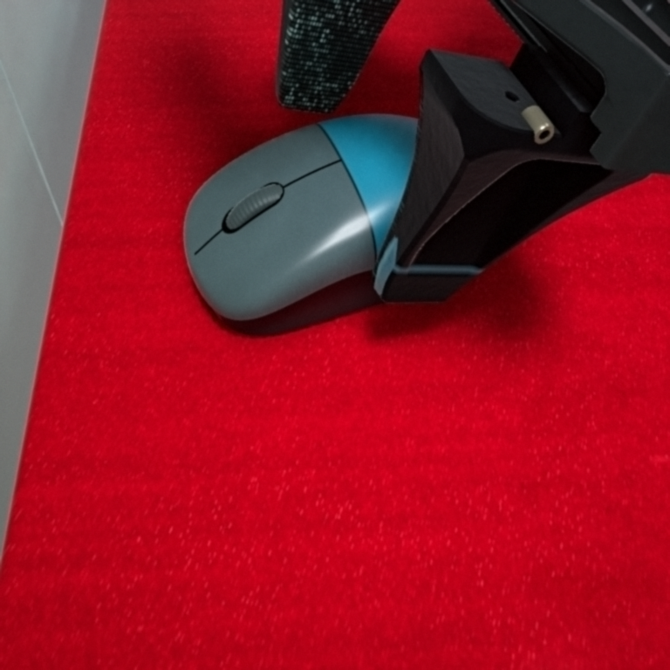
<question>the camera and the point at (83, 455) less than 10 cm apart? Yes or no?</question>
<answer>no</answer>
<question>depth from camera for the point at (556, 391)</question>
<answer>22.8 cm</answer>
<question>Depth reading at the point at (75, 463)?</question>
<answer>21.4 cm</answer>
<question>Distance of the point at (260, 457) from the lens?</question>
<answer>21.5 cm</answer>
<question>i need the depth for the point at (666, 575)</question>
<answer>19.6 cm</answer>
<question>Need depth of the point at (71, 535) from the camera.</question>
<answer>20.2 cm</answer>
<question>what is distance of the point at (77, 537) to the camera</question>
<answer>20.2 cm</answer>
